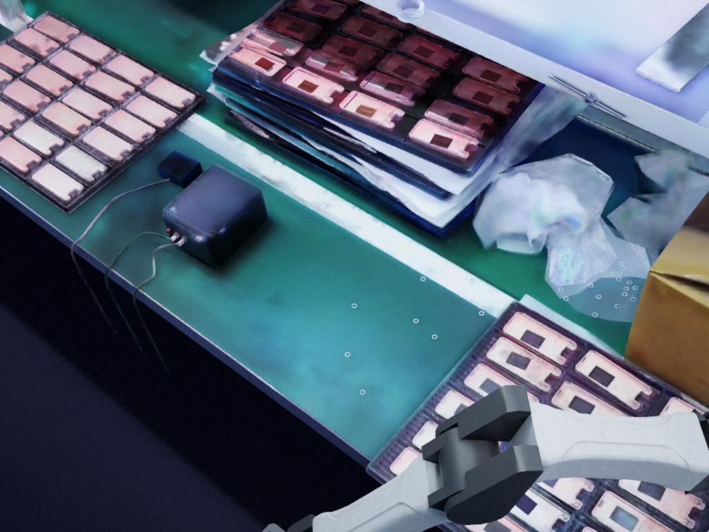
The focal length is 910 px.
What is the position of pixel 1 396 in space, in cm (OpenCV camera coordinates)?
(-87.6, 32.4, 226.2)

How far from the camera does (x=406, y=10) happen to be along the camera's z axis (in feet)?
3.688

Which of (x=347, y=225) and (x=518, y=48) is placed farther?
(x=347, y=225)

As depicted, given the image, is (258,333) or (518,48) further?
(258,333)

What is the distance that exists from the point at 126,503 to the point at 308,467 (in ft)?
1.370

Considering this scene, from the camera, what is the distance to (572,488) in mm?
1189

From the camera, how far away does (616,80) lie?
3.233ft

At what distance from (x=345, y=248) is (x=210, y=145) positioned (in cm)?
36.0

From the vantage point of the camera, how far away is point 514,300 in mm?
1375

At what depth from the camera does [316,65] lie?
1532mm

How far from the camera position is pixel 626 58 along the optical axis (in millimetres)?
1006

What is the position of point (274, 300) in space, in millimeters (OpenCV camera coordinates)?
(-126, 54, 1438)

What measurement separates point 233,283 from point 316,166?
0.274 meters

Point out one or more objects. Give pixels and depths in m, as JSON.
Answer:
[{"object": "pink case", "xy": [518, 355], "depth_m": 1.318}, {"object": "flat grey slab", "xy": [693, 59], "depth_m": 0.984}, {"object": "black work tray", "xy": [453, 382], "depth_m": 1.307}]

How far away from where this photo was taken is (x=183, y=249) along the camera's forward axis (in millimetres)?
1521

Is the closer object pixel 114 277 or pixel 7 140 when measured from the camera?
pixel 114 277

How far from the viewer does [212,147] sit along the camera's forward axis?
1.663 meters

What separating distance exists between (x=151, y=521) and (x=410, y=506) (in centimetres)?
125.6
